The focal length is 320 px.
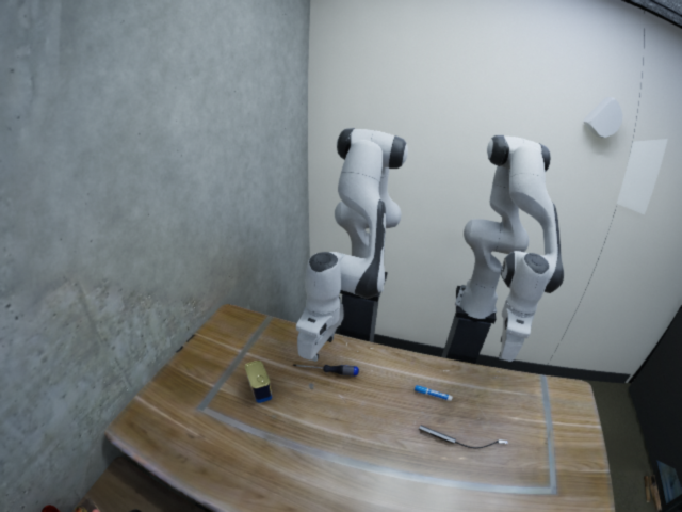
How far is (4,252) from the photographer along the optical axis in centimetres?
41.2

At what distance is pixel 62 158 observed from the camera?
1.695 ft

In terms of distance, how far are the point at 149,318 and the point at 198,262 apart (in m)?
0.28

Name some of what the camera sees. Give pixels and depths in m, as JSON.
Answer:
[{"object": "screwdriver", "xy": [336, 369], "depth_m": 0.973}]

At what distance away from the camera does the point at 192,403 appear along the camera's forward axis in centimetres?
83.5

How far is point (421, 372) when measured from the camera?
0.99 m

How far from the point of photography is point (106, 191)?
66.2 cm

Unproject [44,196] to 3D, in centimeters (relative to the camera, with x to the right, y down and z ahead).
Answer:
(-65.3, -13.0, 49.2)

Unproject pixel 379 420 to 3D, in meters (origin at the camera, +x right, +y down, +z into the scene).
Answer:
(0.110, 0.467, 0.834)

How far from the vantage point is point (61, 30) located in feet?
1.28

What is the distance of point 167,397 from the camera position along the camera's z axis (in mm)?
840

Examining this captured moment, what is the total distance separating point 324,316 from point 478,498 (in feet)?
2.07

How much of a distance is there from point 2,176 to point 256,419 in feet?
2.88

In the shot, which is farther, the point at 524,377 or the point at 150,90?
the point at 524,377

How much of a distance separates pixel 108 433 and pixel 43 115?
0.86 meters

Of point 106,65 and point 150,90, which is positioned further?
point 150,90

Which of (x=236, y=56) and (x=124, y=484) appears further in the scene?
(x=236, y=56)

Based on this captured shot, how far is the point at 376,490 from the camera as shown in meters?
0.65
